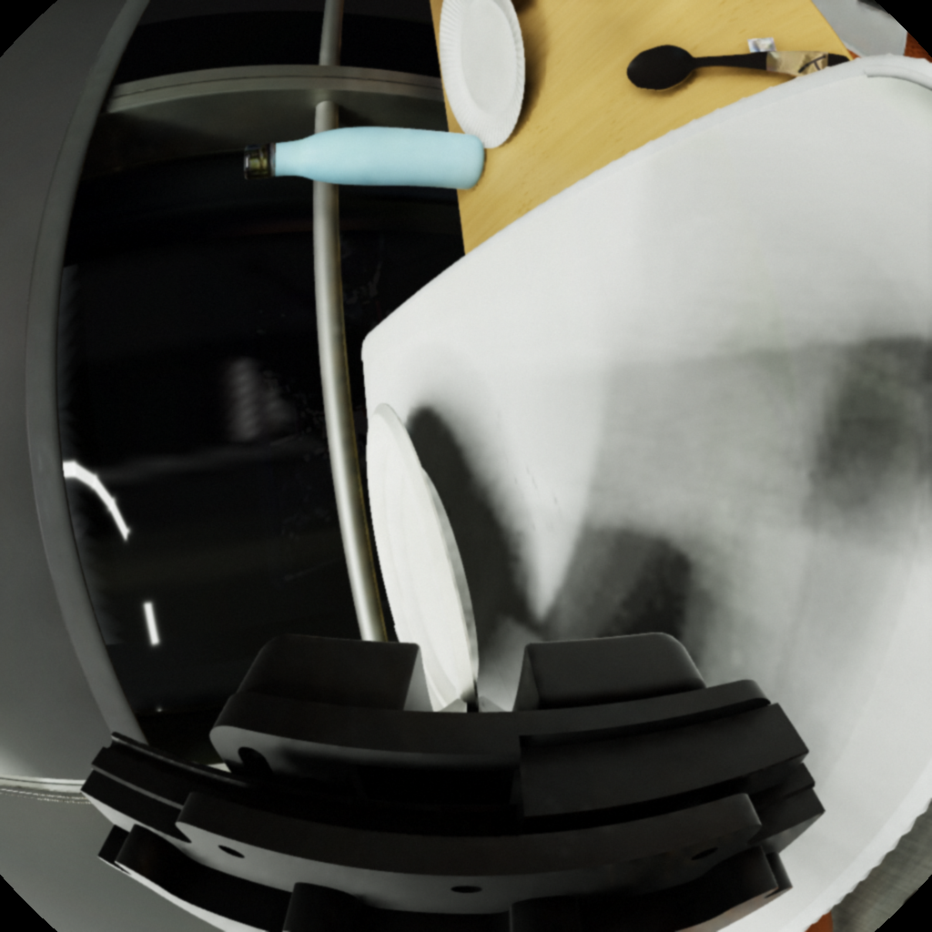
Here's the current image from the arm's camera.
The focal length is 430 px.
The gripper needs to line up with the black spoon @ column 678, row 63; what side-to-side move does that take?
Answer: Right: 133 millimeters.
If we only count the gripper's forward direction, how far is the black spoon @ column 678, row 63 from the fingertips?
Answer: 129 millimeters.
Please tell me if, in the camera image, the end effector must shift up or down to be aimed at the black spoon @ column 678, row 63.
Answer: Up.
